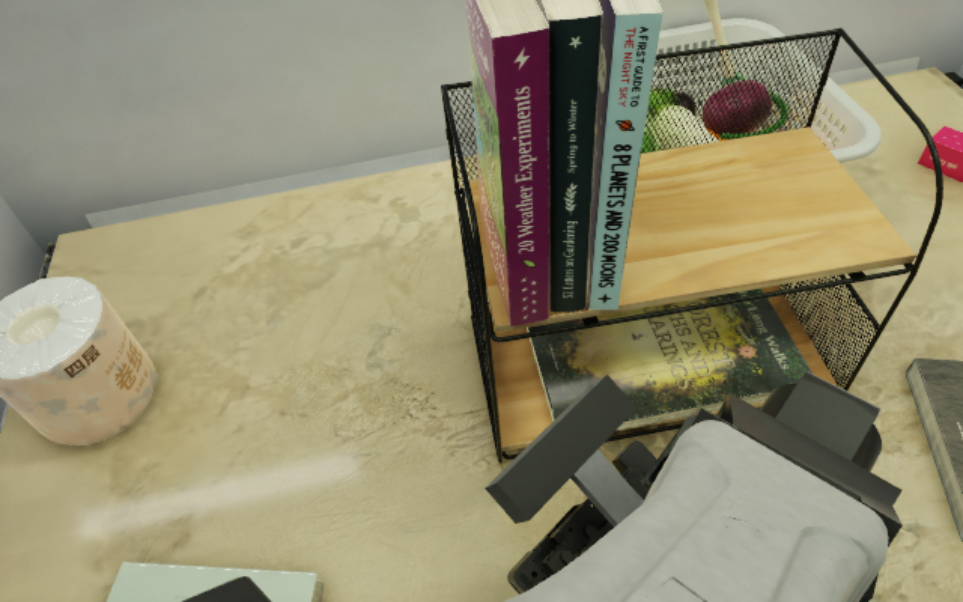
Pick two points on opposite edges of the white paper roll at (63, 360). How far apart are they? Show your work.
True size: about 14.6 cm
Edge pixels: (13, 293), (117, 434)
Apparent size = sqrt((117 - 13)^2 + (434 - 293)^2) = 175 px
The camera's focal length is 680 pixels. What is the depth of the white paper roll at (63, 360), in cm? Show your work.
Distance from the camera = focal length * true size / apparent size = 680 * 14.6 / 175 = 56.7 cm
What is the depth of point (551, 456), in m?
0.359
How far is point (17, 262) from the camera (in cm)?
76.1
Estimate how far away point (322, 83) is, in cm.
75.1
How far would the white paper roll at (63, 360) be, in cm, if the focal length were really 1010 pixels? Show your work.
Distance from the camera = focal length * true size / apparent size = 1010 * 14.6 / 175 = 84.3 cm
